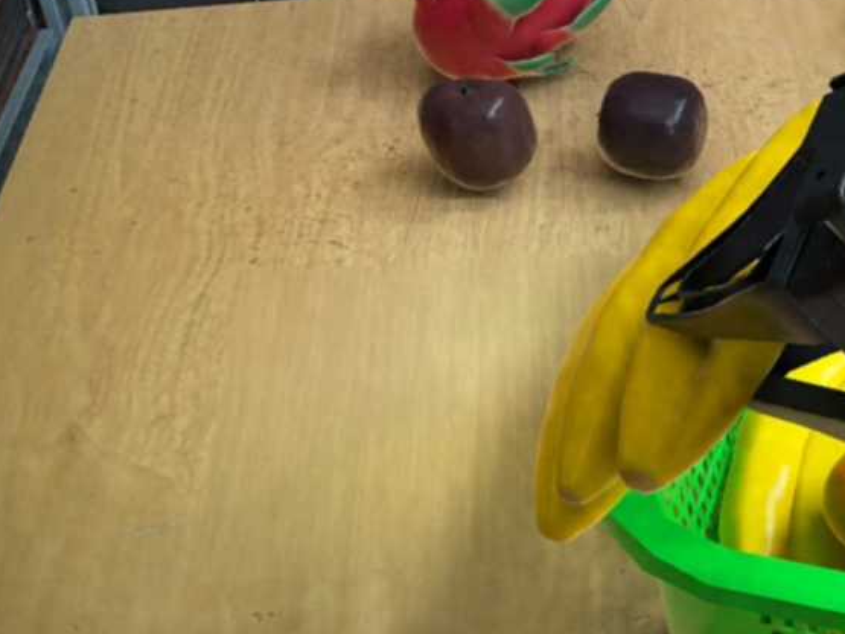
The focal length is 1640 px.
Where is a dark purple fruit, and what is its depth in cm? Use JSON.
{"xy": [500, 134], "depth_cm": 84.1}
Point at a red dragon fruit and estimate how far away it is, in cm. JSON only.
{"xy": [498, 14], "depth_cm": 90.9}
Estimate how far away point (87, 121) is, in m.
0.969
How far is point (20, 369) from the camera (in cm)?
78.9
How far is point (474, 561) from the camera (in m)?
0.668
